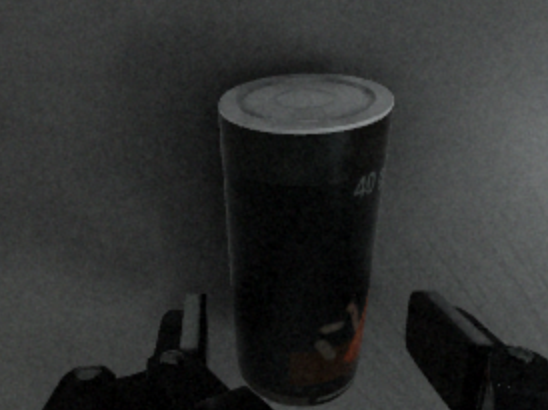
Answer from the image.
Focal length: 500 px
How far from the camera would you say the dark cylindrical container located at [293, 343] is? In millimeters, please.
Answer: About 137 mm.
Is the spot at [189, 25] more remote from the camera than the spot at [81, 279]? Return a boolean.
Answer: false
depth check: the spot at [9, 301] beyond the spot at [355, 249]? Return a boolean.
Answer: true
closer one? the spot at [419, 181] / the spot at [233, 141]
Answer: I'd say the spot at [233, 141].
